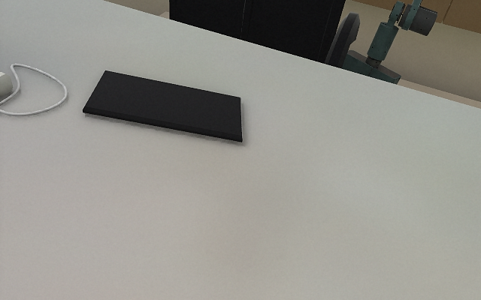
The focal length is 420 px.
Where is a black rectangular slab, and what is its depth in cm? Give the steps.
Position in the image: (141, 97)
Edge pixels: (93, 91), (241, 119)
Span in the image = √((241 − 93)² + (119 − 91)²) = 151 px
Physical span ≈ 15.8 cm
Depth = focal length × physical span ÷ span in the image = 420 × 15.8 ÷ 151 = 43.9 cm
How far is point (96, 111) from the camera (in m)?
0.419
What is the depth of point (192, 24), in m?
1.136
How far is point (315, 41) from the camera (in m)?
1.041
